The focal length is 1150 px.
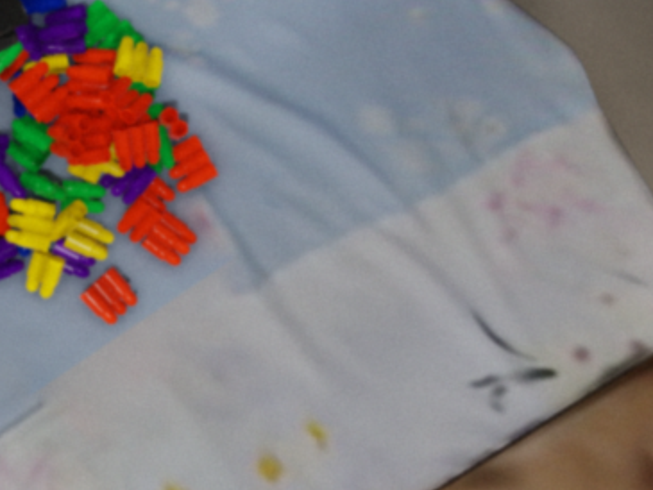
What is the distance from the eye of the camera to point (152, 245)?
3.366 ft

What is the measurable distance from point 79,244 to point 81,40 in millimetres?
179

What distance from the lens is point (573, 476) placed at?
1128mm

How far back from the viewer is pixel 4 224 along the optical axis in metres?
0.989

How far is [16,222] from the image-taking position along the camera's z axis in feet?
3.204

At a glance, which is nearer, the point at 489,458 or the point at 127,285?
the point at 127,285

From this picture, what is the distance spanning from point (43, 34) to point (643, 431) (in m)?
0.685

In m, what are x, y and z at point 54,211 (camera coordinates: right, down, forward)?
(-0.238, -0.029, 0.993)

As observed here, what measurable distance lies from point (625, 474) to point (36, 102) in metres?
0.664

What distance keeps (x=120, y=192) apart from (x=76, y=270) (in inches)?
3.17

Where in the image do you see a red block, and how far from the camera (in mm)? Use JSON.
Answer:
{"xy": [197, 161], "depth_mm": 1037}

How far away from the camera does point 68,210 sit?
0.995 metres

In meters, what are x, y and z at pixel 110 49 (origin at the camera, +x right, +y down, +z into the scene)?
(-0.194, -0.176, 1.022)

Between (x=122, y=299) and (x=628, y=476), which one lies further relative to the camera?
(x=628, y=476)

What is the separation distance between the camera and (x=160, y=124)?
1028 millimetres

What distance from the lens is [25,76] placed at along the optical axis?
97.6 centimetres

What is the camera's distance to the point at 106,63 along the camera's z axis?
100.9 cm
